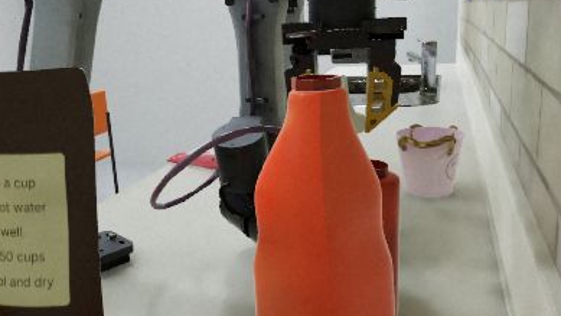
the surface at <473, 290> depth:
559 millimeters
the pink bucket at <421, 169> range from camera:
816 millimeters
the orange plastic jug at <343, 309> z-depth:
330 millimeters
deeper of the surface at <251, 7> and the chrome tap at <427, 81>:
the chrome tap at <427, 81>
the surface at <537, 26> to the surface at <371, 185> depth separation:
162 millimeters
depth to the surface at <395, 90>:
452 millimeters
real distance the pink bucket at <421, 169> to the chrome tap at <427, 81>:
1124 millimeters
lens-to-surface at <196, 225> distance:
748 millimeters
